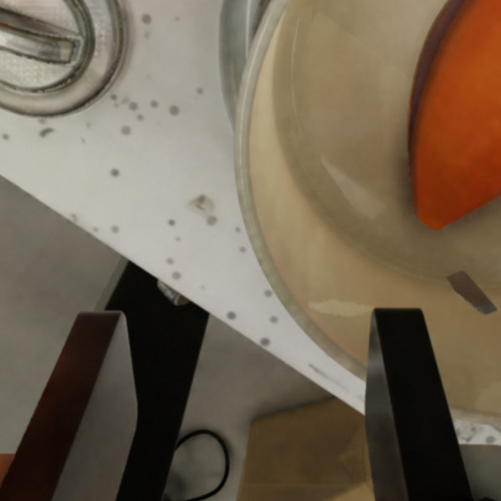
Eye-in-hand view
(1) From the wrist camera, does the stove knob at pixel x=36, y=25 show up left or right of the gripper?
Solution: left
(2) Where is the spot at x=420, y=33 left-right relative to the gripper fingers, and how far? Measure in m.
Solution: 0.039 to the right
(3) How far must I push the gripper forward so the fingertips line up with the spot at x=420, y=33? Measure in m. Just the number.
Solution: 0.096
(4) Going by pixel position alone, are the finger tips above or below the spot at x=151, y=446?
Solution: above
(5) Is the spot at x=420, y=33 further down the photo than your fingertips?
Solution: no
